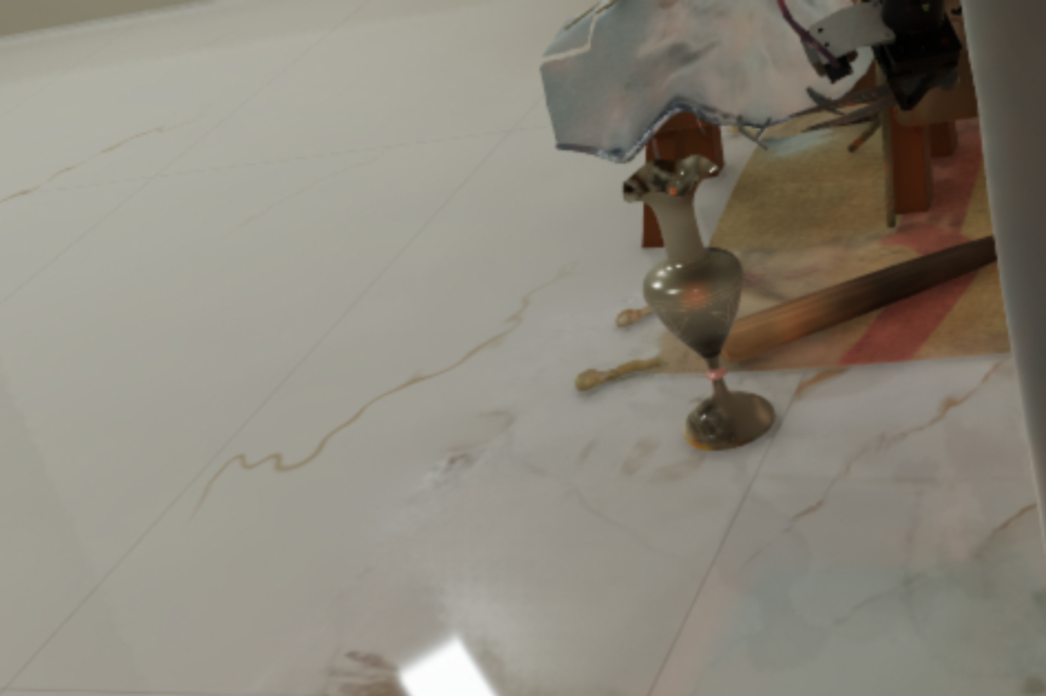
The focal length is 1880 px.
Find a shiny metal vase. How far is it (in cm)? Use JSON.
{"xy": [708, 277], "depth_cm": 156.5}
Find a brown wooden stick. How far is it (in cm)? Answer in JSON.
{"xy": [974, 252], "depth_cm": 177.6}
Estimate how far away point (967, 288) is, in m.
1.766
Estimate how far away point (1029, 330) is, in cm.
104.8
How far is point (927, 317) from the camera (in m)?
1.738
